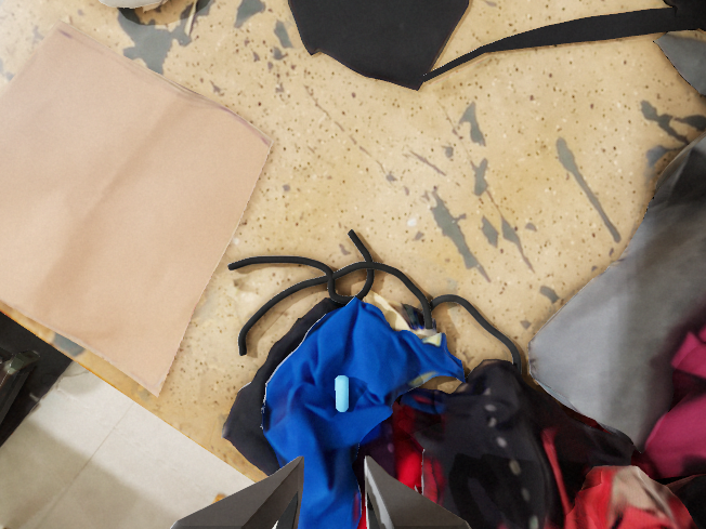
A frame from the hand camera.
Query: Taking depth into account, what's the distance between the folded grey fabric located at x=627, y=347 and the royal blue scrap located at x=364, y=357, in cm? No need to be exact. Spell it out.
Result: Nineteen centimetres.
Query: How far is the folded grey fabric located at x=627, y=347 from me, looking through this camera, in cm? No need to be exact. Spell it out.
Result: Twenty centimetres.
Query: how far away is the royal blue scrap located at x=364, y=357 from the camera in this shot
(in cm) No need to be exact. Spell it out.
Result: Twenty-two centimetres.
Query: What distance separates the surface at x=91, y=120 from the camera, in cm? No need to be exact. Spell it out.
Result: Twenty-one centimetres.
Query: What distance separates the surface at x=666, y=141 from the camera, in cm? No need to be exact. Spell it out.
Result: Twenty-three centimetres.
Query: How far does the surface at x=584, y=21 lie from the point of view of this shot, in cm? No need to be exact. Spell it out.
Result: Twenty-one centimetres.
